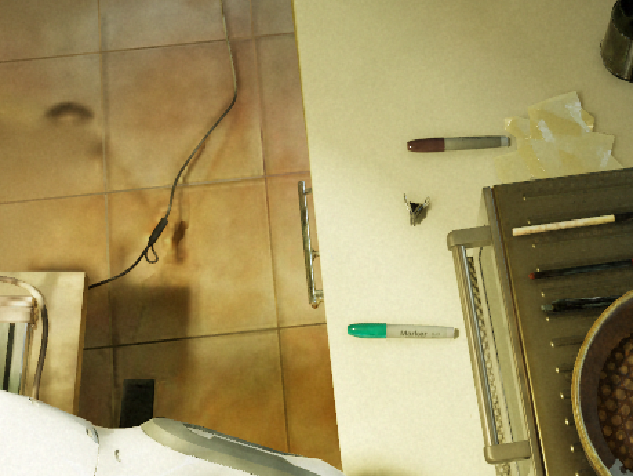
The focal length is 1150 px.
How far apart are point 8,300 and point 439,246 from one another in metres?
0.618

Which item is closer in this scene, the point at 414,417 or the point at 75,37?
the point at 414,417

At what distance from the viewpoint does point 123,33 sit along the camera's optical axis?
9.053ft

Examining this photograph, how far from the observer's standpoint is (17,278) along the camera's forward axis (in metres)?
1.719

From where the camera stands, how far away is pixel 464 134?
1.595 m

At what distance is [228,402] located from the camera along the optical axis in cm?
242.8

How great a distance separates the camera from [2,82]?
273.0 centimetres

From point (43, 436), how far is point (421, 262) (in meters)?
0.716

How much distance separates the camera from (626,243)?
125.8cm

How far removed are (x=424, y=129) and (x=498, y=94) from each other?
4.64 inches

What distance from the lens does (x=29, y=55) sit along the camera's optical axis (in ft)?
9.027

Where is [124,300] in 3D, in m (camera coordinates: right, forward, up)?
(-0.414, 2.522, -0.135)

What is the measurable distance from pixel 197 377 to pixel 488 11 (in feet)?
3.678

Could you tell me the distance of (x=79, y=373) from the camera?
1.682m

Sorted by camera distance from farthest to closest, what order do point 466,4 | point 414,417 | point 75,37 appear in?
1. point 75,37
2. point 466,4
3. point 414,417

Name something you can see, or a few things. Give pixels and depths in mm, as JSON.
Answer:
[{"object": "marker", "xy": [422, 146], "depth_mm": 1567}]

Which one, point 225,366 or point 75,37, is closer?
point 225,366

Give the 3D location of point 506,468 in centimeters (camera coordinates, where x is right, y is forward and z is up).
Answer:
(23.8, 142.6, -28.8)
